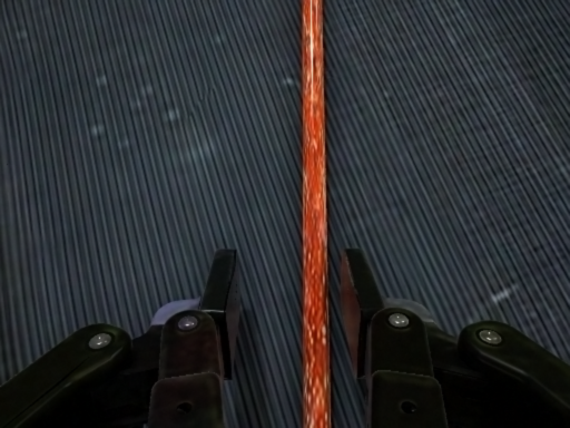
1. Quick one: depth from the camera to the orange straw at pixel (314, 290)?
148 millimetres.
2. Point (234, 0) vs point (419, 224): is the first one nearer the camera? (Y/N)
N.
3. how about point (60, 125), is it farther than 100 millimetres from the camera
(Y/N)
Y.
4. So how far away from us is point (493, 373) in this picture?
89 millimetres.
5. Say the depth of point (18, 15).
198 millimetres.
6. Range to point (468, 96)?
182 millimetres.
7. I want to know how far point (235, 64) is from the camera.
189 millimetres.
